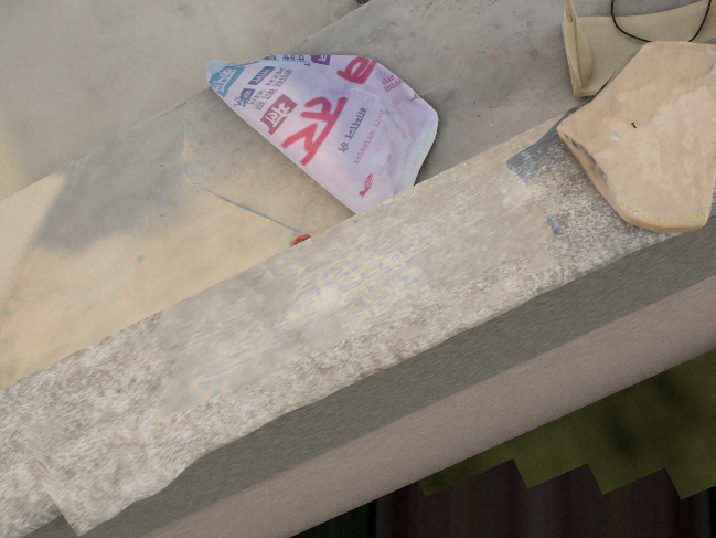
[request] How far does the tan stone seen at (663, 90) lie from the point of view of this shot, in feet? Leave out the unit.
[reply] 5.0
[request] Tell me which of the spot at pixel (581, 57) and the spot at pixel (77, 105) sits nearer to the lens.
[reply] spot at pixel (581, 57)
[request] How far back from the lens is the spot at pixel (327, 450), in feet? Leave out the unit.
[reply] 8.2
